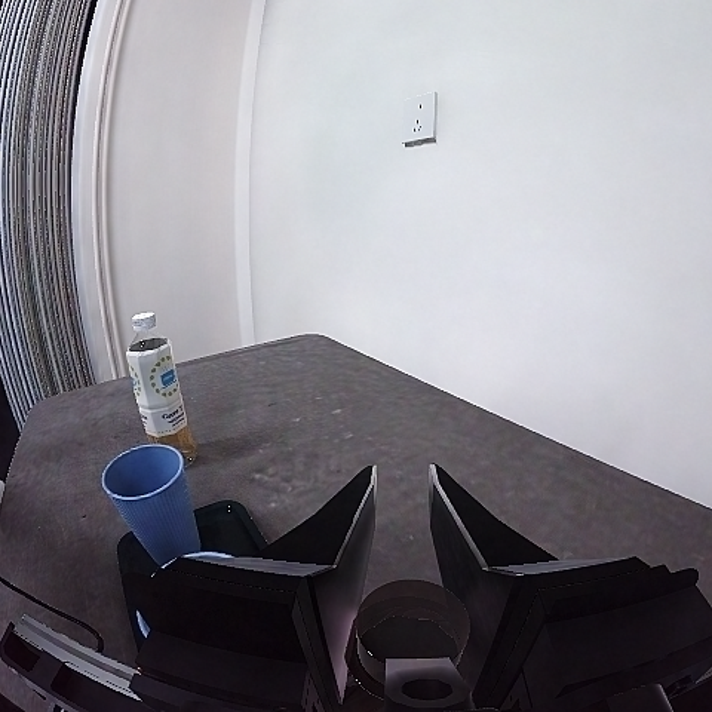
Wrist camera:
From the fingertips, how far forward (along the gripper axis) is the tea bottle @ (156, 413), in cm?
27.0
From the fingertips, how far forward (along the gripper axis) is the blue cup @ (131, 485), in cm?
14.4
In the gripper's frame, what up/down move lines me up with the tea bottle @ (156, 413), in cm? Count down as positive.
+11.4
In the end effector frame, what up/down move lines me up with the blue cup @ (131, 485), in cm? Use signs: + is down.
+13.3
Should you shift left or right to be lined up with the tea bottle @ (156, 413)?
left
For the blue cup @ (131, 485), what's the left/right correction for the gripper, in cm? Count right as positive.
-26.6
